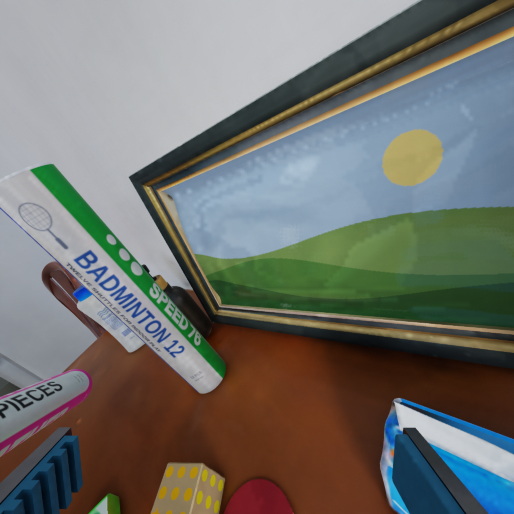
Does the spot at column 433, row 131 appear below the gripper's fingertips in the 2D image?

no

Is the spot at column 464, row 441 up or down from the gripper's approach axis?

down

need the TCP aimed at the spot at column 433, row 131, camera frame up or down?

up

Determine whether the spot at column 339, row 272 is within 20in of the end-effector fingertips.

yes

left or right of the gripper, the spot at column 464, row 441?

right

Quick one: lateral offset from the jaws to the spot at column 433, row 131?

right: 6.4in

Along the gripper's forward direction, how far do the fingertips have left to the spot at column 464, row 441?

3.2in

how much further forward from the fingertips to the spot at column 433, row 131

6.3in

